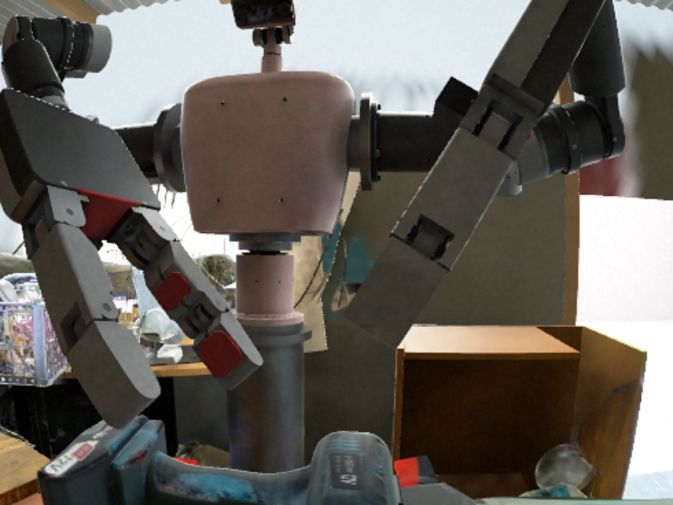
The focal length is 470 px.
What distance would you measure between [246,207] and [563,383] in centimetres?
115.7

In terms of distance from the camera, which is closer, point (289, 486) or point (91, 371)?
point (91, 371)

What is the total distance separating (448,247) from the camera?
240 mm

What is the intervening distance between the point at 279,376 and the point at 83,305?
544 millimetres

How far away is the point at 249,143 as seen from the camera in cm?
70.8

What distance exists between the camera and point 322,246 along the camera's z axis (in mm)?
1518

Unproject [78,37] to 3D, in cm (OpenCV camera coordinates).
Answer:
(-28.7, -24.0, 43.5)

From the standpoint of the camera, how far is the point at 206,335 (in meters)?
0.348

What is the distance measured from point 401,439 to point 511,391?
0.375 metres

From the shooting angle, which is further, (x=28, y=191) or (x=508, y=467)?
(x=508, y=467)

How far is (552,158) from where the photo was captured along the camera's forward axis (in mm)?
460

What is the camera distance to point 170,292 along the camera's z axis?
348mm

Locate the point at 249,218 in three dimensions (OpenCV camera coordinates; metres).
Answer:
(-0.133, -0.051, 0.711)

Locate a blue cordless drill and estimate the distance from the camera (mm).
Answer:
(113, 497), 247 mm

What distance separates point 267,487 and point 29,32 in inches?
18.79

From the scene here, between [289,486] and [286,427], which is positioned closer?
[289,486]

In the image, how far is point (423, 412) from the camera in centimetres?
138.6

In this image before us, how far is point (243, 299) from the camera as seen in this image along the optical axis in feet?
2.501
